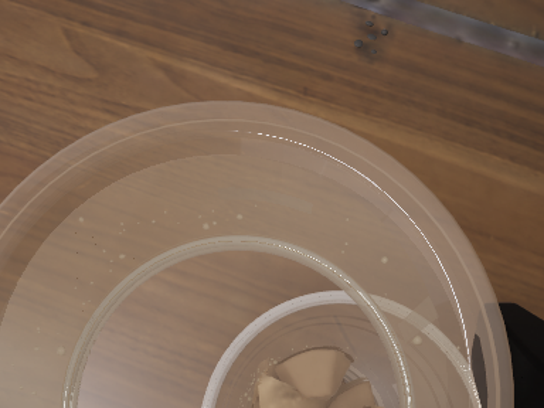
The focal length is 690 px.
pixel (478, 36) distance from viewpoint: 409 millimeters
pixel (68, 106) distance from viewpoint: 385 millimeters
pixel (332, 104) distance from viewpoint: 392 millimeters
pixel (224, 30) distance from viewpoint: 403 millimeters
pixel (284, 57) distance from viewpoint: 400 millimeters
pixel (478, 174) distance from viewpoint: 384 millimeters
